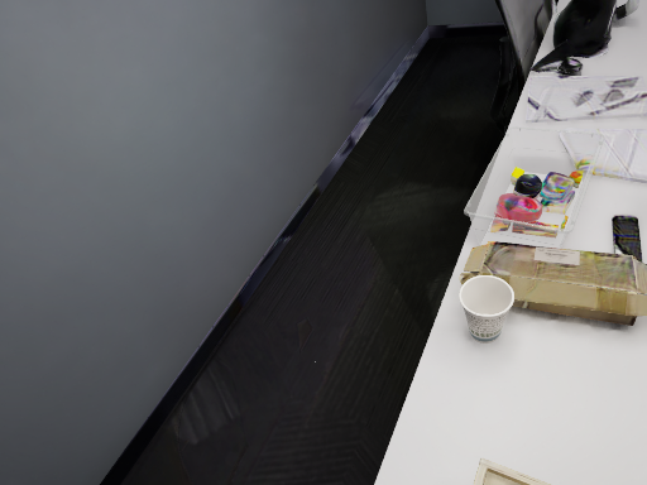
[request] Report the depth value at the black bag at (584,37). Report lengths in m.
[reply] Approximately 1.45 m.
[request] Along the camera's optical axis, how much farther is the spot at (56,447) than the paper cup at (477,293), in m?
[reply] Approximately 0.55 m.
[request] I want to know how far the spot at (368,483) is from the camera. Report lengths in m.
[reply] Approximately 1.43 m.
[request] How much is the distance from the spot at (92,273) to the paper cup at (477,293), in m?
[reply] Approximately 1.13 m.
[request] So which is further, the spot at (338,483) or the spot at (471,301)?
[reply] The spot at (338,483).
[request] I want to know how far the spot at (66,325) is from the camera. Report lengths in m.
[reply] Approximately 1.36 m.
